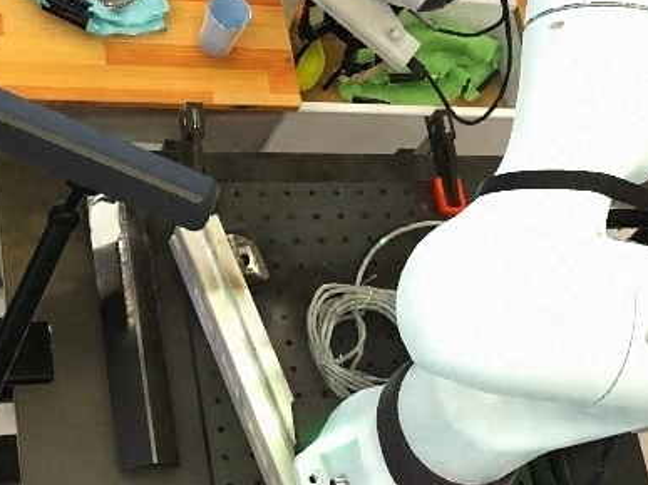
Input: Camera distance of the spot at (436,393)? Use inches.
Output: Roughly 35.8 inches from the viewpoint.
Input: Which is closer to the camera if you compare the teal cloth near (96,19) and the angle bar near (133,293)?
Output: The angle bar.
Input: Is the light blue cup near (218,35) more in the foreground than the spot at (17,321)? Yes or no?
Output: no
